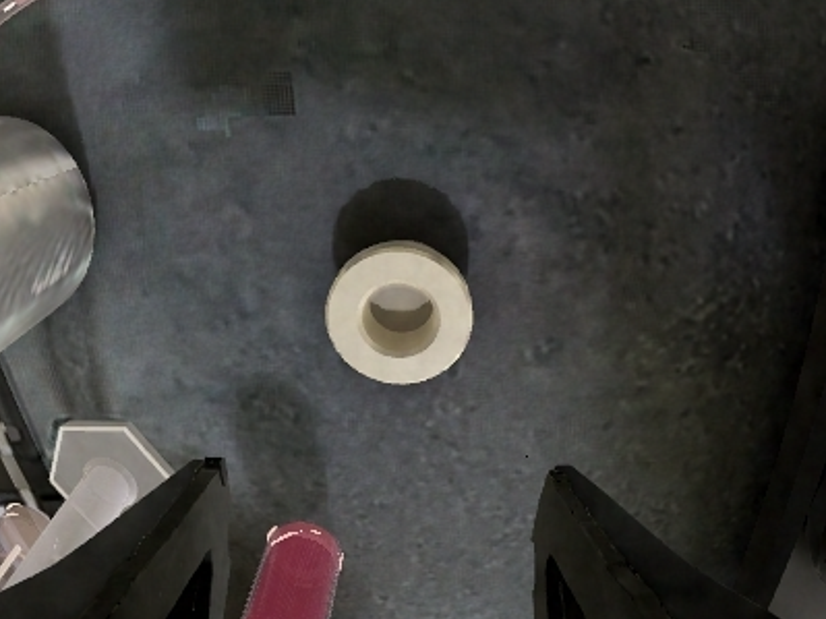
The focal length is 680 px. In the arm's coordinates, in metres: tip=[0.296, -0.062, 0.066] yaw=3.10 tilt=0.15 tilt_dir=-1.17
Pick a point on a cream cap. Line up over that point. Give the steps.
Cream cap: pixel (377, 328)
Going straight down, the gripper lands at: (408, 312)
Error right in the picture ~ -0.007 m
Error up in the picture ~ -0.003 m
Picture right, in the arm's axes = (cos(yaw), sin(yaw)) = (cos(3.10), sin(3.10)) = (-0.999, 0.042)
Picture up, in the arm's axes = (-sin(yaw), cos(yaw)) = (-0.042, -0.999)
Move = error right * picture right + error up * picture up = -0.007 * (-0.999, 0.042) + (-0.003) * (-0.042, -0.999) = (0.007, 0.003) m
Goal = tip + move = (0.296, -0.062) + (0.007, 0.003) = (0.303, -0.059) m
Distance to move = sqrt(0.007**2 + 0.003**2) = 0.008 m
Lined up to begin with (within 0.02 m)? 0.008 < 0.02, so yes
